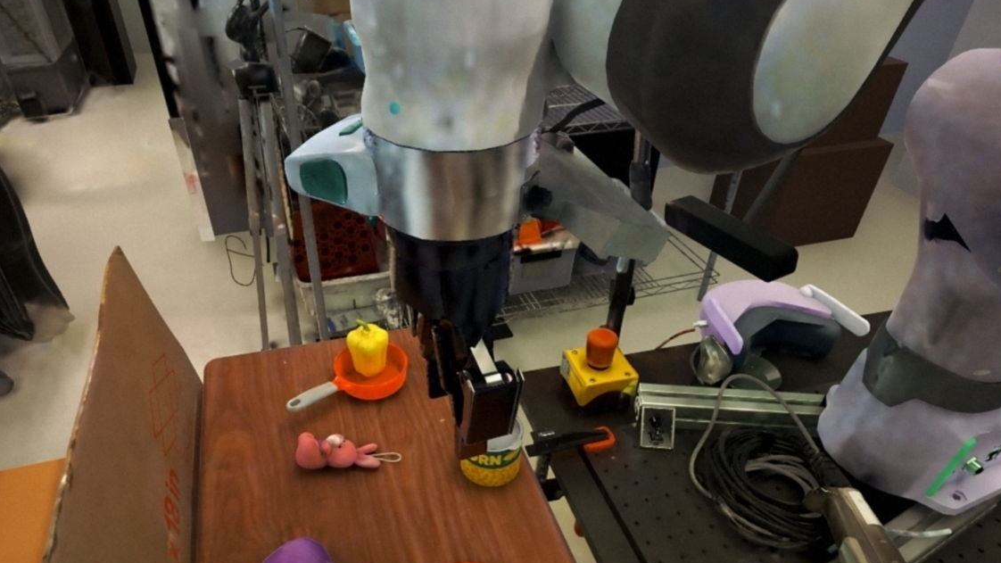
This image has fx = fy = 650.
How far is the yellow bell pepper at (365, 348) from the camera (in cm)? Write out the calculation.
True size ≈ 6.3 cm
Edge pixels: (363, 374), (369, 323)
Size in the image = √((369 - 363)² + (374 - 323)²) = 51 px
Distance from the camera = focal length · true size / size in the image = 650 · 6.3 / 51 = 80.3 cm
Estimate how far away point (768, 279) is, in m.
0.649
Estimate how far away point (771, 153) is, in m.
0.241
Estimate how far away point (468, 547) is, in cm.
62.5
